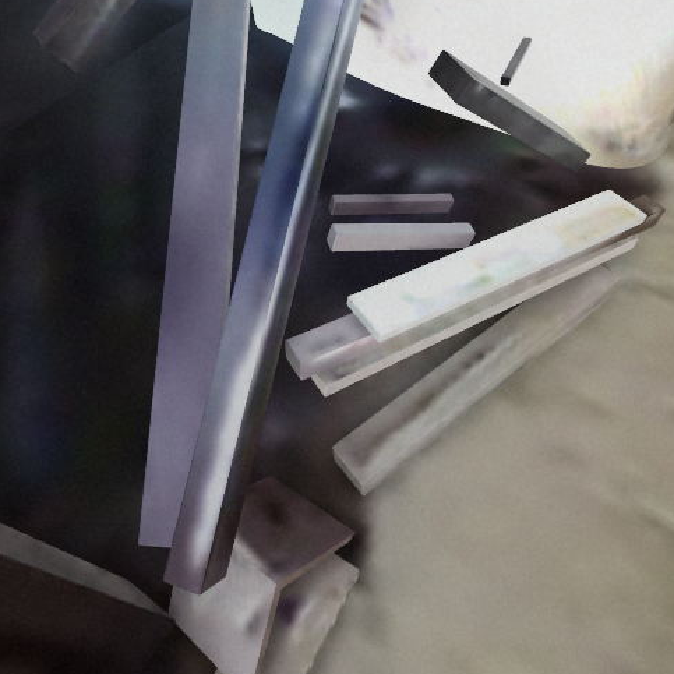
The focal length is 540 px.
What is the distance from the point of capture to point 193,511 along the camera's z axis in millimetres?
171

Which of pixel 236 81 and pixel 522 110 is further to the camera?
pixel 522 110

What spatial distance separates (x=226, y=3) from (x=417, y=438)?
0.200 m

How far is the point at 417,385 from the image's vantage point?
0.250 m

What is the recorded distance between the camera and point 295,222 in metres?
0.177

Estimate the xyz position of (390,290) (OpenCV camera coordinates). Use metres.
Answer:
(0.022, -0.019, 0.224)

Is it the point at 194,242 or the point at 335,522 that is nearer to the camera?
the point at 194,242

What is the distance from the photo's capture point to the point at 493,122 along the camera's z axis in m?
0.254

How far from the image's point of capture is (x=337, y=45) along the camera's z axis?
0.584 feet

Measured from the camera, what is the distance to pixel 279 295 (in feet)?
0.582

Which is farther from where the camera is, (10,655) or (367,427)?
(367,427)

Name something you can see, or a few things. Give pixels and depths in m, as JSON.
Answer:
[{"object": "grey offcut", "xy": [514, 346], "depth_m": 0.256}]

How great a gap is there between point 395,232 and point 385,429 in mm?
87

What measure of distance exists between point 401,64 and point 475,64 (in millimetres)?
58

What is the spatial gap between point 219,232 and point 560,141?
0.189 meters

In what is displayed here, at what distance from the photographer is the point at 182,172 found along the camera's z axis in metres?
0.208

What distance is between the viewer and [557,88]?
0.321 meters

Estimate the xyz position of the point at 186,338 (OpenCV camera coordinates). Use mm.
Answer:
(-54, 1, 192)
